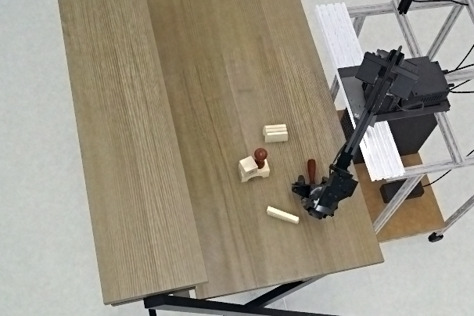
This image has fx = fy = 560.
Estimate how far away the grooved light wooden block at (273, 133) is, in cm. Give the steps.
Physical span ~ 5.8 cm
Edges: (262, 134), (287, 132)
Span in the image = sqrt((287 - 262)**2 + (134 - 132)**2) = 25 px
Depth = focal length * physical span / span in the image = 560 * 5.8 / 25 = 129.9 cm
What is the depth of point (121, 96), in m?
1.104
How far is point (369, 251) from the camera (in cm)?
120.1
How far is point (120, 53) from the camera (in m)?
1.139
